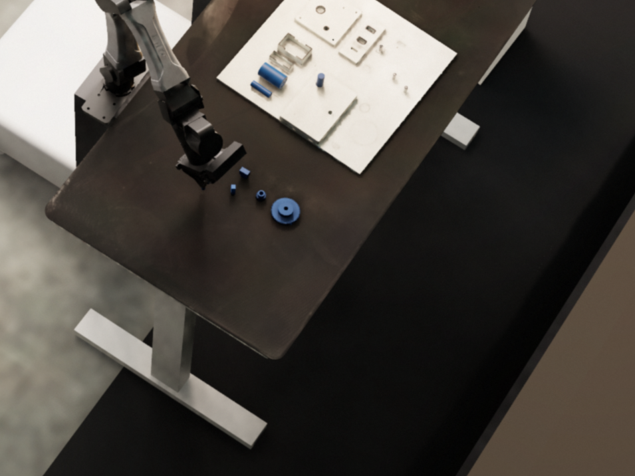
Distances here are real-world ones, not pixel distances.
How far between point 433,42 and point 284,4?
345 mm

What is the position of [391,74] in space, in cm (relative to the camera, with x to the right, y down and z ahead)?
(16.3, -36.3, 448.5)

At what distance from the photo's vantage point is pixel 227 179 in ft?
14.246

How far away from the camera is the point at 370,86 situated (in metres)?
4.466

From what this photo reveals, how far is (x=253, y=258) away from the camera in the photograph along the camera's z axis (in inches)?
168.06

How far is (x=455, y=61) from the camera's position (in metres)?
4.522

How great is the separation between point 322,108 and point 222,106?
8.61 inches

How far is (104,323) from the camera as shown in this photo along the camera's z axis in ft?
16.225

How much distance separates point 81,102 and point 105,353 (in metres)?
0.776

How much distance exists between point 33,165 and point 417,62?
1.081 meters

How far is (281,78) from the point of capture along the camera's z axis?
4.416 metres

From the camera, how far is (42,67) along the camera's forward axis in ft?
16.435

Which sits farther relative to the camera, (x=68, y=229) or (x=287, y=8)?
(x=287, y=8)

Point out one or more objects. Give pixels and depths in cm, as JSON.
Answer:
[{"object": "white task board", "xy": [372, 44], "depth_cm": 450.3}]

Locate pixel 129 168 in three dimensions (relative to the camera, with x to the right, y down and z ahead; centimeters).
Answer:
(-40.1, -14.8, 433.2)

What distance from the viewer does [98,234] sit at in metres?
4.259

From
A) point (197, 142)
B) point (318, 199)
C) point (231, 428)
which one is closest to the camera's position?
point (197, 142)

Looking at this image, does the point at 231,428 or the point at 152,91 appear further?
the point at 231,428
